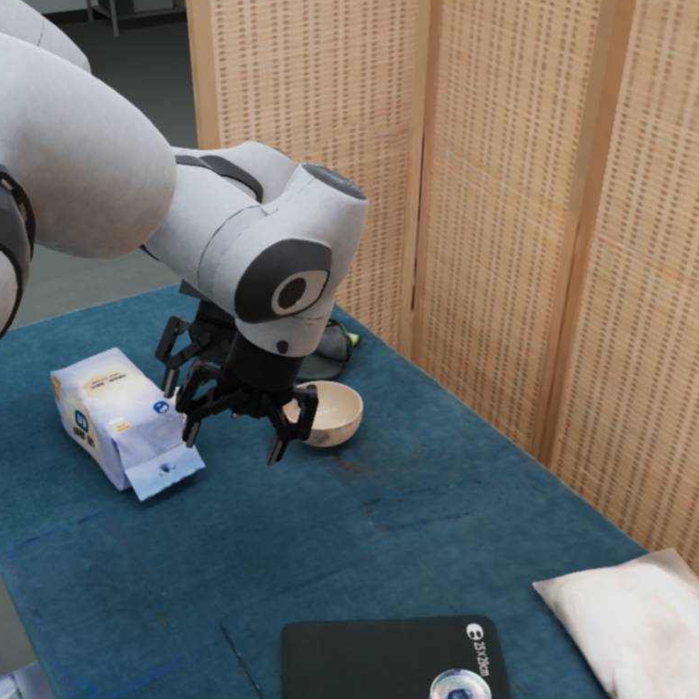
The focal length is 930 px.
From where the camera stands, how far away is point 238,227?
78.8cm

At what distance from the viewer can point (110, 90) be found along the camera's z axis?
0.57 m

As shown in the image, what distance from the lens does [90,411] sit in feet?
4.11

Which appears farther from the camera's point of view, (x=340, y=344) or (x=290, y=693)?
(x=340, y=344)

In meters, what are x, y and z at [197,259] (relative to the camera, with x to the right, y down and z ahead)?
(-0.131, -0.077, 0.798)

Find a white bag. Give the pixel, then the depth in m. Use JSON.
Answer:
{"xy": [655, 683], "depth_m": 0.959}

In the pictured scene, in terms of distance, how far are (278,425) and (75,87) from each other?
52.1 cm

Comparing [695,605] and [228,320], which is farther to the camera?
[228,320]

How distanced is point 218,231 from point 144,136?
21.3 cm

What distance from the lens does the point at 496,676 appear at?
1.01 m

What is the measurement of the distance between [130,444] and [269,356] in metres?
0.39

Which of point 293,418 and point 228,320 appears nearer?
point 228,320

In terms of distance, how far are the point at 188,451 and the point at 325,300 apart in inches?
18.06

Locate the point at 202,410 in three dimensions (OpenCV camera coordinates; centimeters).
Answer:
(-15.4, 6.4, 97.1)

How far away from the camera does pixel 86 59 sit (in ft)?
3.15

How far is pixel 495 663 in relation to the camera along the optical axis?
1026 millimetres

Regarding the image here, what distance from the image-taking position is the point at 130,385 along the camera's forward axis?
128.5 centimetres

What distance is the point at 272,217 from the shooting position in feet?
2.63
